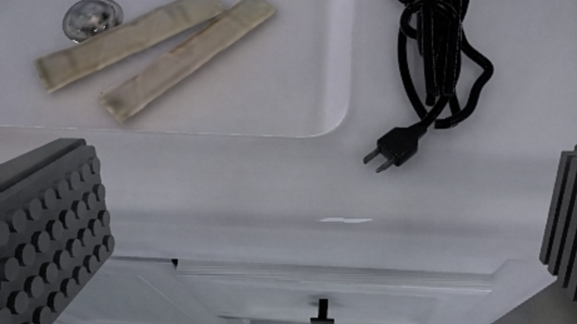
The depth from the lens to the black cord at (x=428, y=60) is 31.5 cm.
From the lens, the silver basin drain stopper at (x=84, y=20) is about 54.8 cm away.
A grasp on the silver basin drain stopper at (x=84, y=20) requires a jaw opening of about 5.0 cm.
